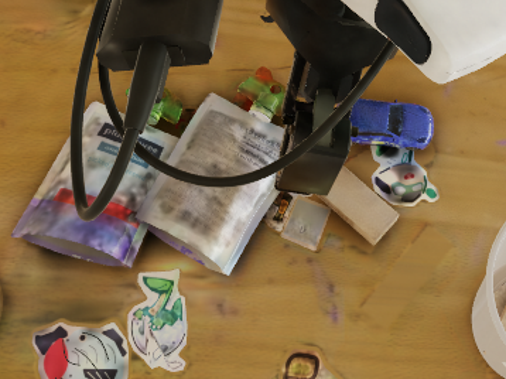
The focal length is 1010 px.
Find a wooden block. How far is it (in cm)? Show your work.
Location: (366, 214)
Opposite edges: (346, 220), (372, 190)
Size in the image = √((372 − 346)² + (220 − 190)²) = 40 px
Actual size ≈ 2.6 cm
Distance = focal length × actual size / size in the image = 1010 × 2.6 / 40 = 65.7 cm
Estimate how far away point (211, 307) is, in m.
0.660
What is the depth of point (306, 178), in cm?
50.6
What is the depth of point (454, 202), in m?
0.703
